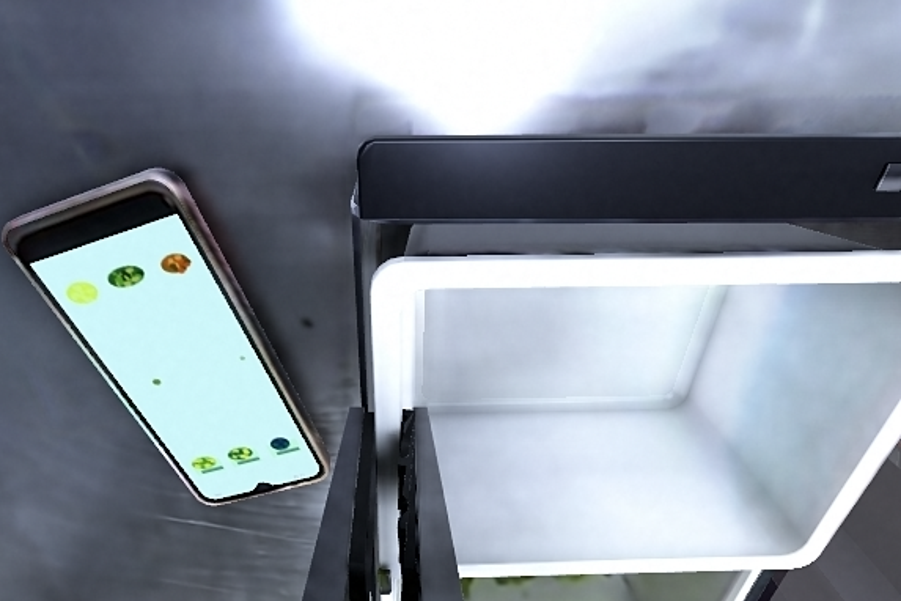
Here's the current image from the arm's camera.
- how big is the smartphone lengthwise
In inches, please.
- ~6.4 inches
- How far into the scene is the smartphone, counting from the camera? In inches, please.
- ~8.9 inches
